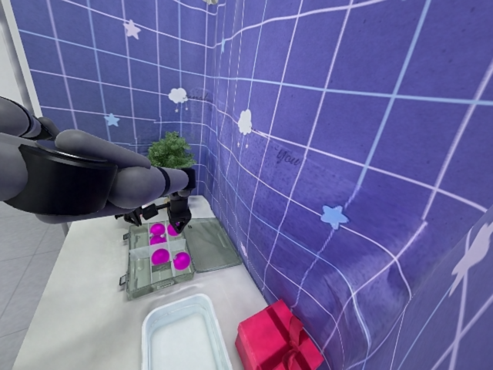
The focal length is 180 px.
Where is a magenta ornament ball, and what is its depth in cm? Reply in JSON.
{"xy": [180, 264], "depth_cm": 58.2}
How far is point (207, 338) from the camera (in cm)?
45.5
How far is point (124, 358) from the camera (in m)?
0.397
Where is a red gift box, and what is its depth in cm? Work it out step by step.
Pixel: (292, 348)
Edges: (250, 362), (304, 330)
Span in pixels = √((304 − 250)² + (362 − 330)²) = 63 px
Real span ≈ 14.4 cm
Distance = focal length × real span ÷ span in pixels = 180 × 14.4 ÷ 63 = 41.1 cm
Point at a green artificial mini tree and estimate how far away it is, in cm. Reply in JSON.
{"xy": [162, 153], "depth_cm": 74.4}
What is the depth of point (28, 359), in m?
0.370
